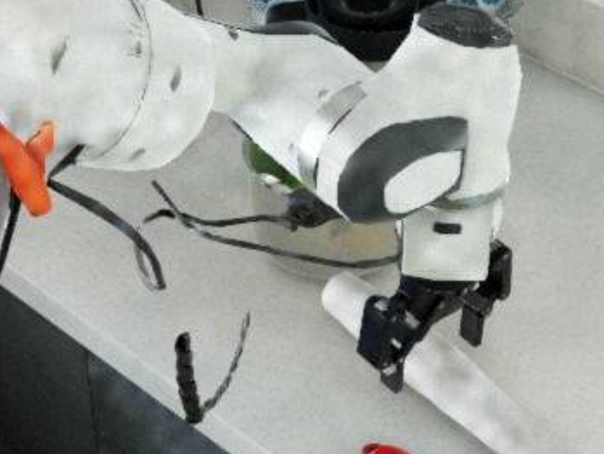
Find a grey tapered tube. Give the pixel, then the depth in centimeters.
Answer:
[483, 399], 123.9 centimeters

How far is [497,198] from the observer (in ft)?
3.708

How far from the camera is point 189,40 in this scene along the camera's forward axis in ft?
2.866

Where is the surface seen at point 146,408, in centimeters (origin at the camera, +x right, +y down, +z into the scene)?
(-14.8, 17.2, 141.9)

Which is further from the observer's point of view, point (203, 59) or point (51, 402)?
point (51, 402)

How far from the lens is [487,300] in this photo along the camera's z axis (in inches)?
49.72

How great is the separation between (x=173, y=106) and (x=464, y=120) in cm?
26.8

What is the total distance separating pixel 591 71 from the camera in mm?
1650

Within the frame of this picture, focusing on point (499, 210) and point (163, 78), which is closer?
point (163, 78)

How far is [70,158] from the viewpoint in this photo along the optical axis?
83.1 cm

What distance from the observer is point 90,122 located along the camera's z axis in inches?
32.80

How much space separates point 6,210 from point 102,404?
728 mm

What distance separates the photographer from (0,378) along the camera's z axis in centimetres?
163.1

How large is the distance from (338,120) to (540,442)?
33.8 cm

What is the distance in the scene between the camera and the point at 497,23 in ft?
3.496

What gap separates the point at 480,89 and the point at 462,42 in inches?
1.43

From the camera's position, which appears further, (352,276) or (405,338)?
(352,276)

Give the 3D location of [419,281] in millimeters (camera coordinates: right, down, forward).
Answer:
(93, 43, 1181)
